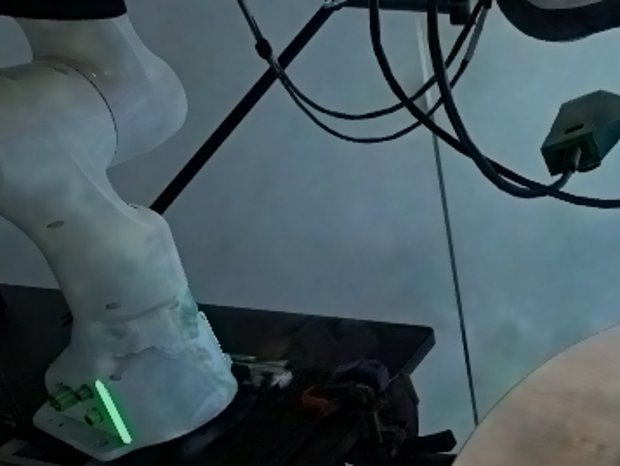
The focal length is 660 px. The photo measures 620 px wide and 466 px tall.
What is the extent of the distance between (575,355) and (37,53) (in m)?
0.68

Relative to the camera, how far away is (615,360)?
791mm

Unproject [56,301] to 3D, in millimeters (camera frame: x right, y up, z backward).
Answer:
(-407, -124, -1359)

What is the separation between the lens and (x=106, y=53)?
0.70m

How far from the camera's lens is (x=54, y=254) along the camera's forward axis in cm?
72.9

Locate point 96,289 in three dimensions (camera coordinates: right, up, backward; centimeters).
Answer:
(-18.8, -5.6, -73.8)

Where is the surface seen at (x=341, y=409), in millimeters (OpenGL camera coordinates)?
(46, -215, -825)

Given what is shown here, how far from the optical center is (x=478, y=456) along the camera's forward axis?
2.317 feet

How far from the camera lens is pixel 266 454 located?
0.76m

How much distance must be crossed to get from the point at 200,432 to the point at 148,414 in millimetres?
83

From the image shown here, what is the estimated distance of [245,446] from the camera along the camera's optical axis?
0.79 meters

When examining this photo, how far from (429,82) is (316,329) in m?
0.49

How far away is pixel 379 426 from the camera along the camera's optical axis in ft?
2.73

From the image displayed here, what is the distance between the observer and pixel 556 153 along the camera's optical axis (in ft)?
1.31

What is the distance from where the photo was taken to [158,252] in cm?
75.3
